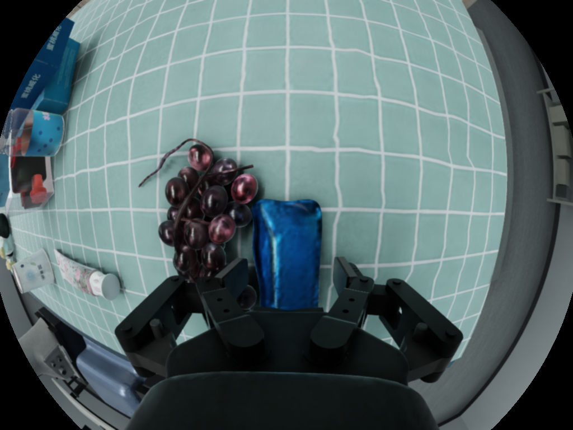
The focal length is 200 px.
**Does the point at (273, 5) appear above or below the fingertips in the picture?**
Above

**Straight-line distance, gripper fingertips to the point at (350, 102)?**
Roughly 142 millimeters

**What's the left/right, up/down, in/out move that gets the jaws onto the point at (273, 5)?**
Left: 16 millimeters, up: 249 millimeters and forward: 17 millimeters

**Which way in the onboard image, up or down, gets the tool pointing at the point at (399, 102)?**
Up

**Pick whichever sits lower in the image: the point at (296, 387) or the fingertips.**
The point at (296, 387)

